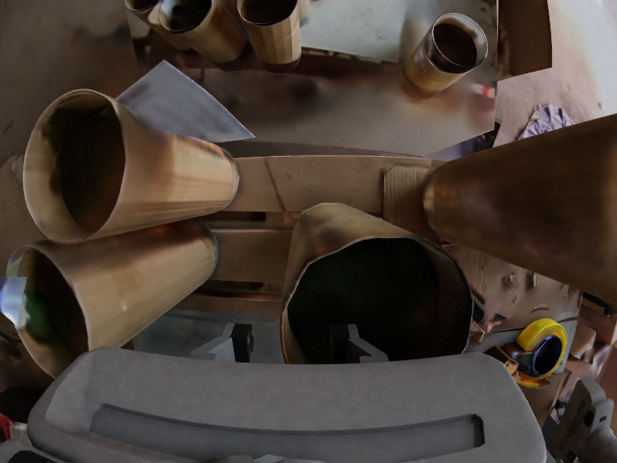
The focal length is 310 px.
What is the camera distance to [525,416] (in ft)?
0.261

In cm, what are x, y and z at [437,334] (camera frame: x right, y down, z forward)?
(9.3, 7.4, 20.1)

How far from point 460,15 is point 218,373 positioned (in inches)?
25.23

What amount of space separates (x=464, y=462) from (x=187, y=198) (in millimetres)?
299

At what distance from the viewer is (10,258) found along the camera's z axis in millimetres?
192

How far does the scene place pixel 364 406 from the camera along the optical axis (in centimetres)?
9.8

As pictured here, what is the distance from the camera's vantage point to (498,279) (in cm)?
47.2

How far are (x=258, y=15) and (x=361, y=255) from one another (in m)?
0.535

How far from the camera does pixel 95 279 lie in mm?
216

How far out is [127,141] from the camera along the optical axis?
0.173m

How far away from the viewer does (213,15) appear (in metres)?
0.475

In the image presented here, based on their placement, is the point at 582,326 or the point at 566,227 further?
the point at 582,326

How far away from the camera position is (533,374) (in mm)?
433

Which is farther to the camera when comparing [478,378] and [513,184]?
[513,184]

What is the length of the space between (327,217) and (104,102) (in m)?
0.218

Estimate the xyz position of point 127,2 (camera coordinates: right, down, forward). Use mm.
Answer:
(-392, -496, 459)

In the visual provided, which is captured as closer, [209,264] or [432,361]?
[432,361]
